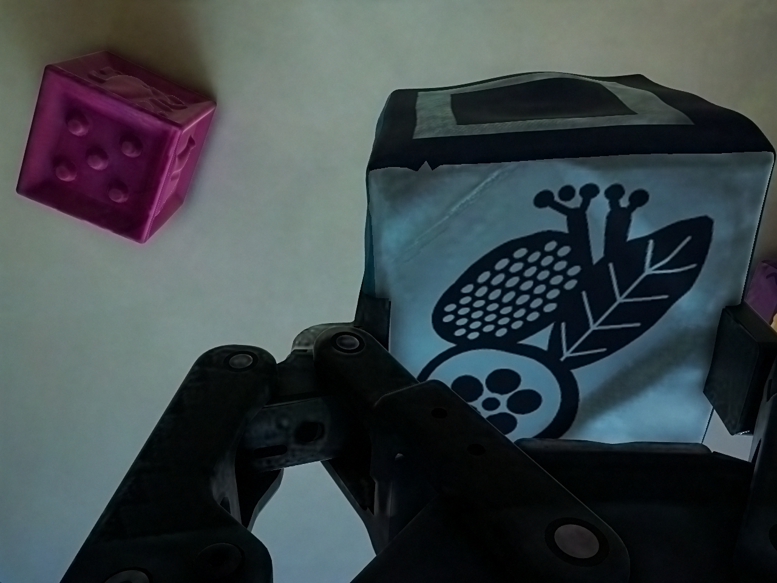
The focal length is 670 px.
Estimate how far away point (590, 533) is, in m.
0.076
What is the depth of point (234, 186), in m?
0.320
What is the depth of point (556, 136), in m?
0.136
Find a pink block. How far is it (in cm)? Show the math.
Pixel: (77, 161)
Edges: (34, 111), (193, 174)
Size in the image = √((193 - 34)² + (174 - 111)²) = 171 px
Real size ≈ 7.4 cm
Distance = focal length × real size / size in the image = 670 × 7.4 / 171 = 29.0 cm
